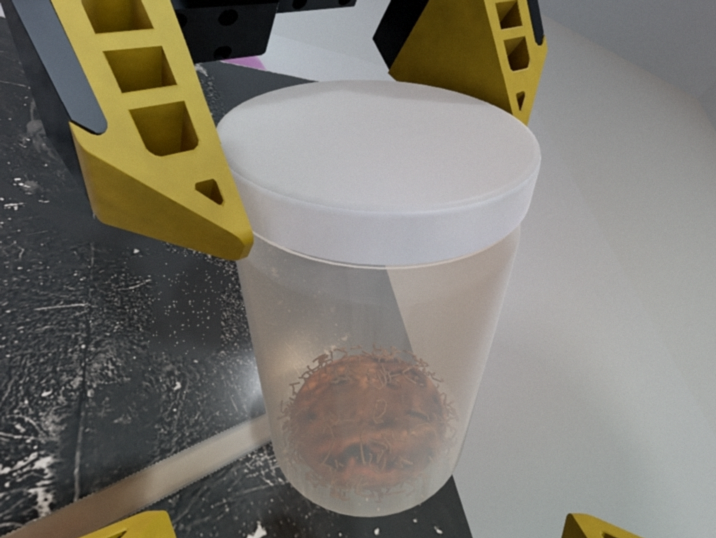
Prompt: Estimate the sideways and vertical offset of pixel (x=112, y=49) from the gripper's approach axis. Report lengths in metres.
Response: left: 0.047 m, then up: 0.107 m

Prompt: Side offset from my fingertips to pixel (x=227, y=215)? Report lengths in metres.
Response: left: 0.030 m

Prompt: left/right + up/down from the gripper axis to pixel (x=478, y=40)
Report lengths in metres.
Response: right: 0.033 m, then up: 0.110 m

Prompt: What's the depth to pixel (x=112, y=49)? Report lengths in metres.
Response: ~0.090 m

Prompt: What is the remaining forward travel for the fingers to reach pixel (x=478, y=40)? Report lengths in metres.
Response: ~0.090 m

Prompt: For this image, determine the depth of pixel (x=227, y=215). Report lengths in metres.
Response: ~0.104 m

